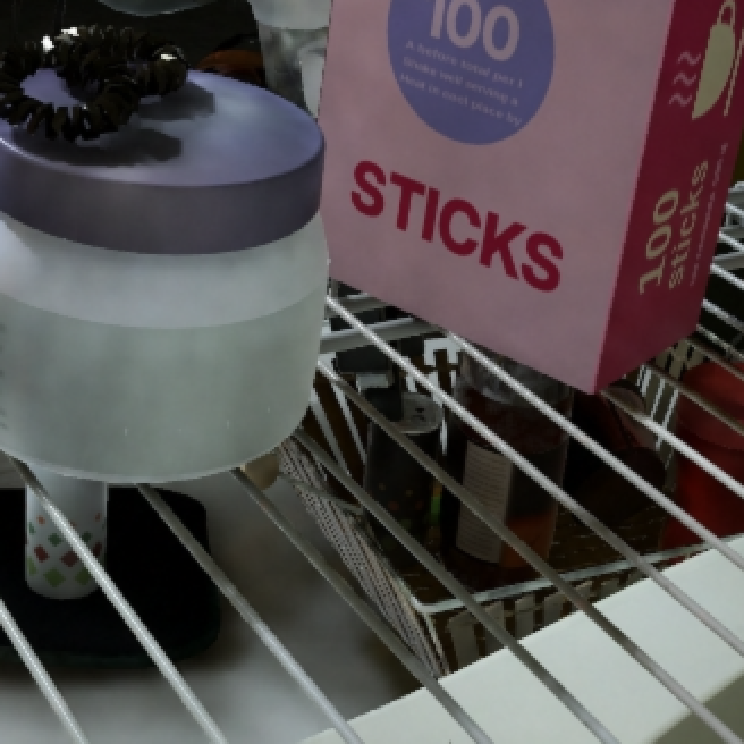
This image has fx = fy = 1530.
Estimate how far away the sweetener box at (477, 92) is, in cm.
48.4
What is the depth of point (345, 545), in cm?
83.9
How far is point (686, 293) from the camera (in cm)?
49.5
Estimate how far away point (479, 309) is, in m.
0.48
